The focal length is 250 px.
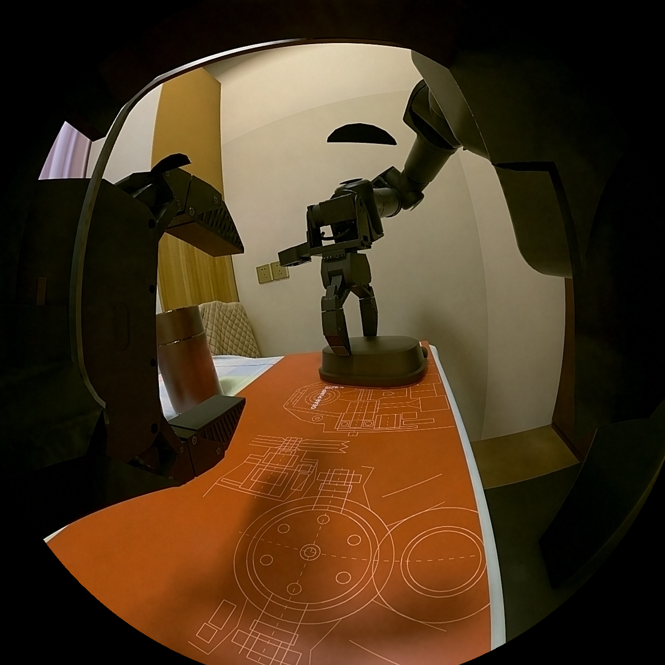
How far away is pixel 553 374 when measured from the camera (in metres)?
0.889

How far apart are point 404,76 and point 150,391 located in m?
1.516

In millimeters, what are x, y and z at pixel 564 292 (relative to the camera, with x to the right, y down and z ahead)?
(1121, -192, 794)

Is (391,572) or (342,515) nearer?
(391,572)

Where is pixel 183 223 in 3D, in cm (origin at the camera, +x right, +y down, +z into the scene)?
(-8.0, -5.9, 10.6)

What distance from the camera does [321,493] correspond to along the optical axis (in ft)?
0.590

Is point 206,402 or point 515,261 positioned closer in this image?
point 206,402

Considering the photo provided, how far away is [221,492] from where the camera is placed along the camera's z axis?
185 mm

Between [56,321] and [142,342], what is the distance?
0.058 meters

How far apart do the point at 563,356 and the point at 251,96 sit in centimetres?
217.6

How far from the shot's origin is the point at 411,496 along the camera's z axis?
15.8 centimetres

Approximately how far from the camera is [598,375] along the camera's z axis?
0.029 ft

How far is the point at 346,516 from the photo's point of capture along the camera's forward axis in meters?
0.151

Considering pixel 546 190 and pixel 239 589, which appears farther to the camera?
pixel 546 190

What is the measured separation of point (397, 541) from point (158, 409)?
0.536 ft

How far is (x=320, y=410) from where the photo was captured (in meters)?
0.330

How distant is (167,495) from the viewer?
0.172 meters
